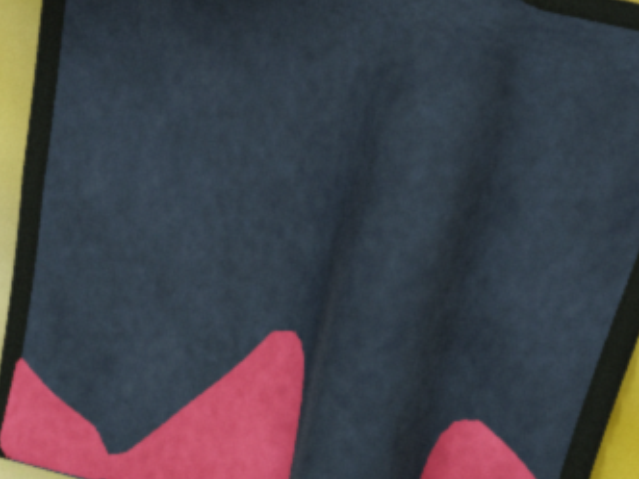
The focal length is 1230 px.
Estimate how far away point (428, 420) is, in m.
0.268
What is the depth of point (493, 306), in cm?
26.5
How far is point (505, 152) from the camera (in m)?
0.262
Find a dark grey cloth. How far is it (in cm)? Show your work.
Location: (489, 218)
Edges: (27, 141), (636, 343)
Size in pixels = √((636 - 27)² + (343 - 141)²) = 642 px
Actual size ≈ 14.4 cm
Depth = focal length · actual size / size in pixels = 1230 · 14.4 / 642 = 27.6 cm
